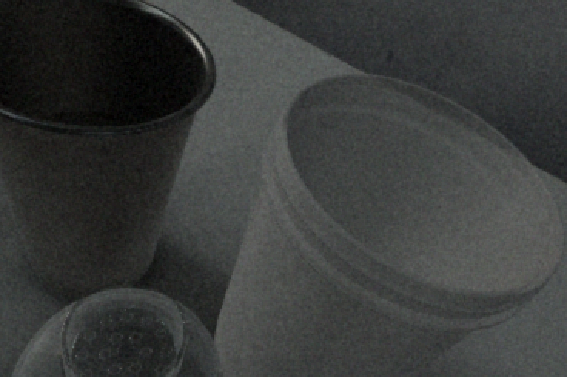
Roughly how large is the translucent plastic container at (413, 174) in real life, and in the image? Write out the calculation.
Real size ≈ 14.1 cm
Edges: (217, 322), (506, 139)
Size in pixels = sqrt((506 - 217)^2 + (322 - 139)^2) = 342 px
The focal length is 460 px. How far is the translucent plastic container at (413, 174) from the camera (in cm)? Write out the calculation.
Depth = focal length * real size / size in pixels = 460 * 14.1 / 342 = 19.0 cm
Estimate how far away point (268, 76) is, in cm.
41.5
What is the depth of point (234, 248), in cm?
28.0
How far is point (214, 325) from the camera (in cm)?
24.4
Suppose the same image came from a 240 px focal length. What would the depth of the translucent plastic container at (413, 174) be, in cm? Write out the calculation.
Depth = focal length * real size / size in pixels = 240 * 14.1 / 342 = 9.9 cm
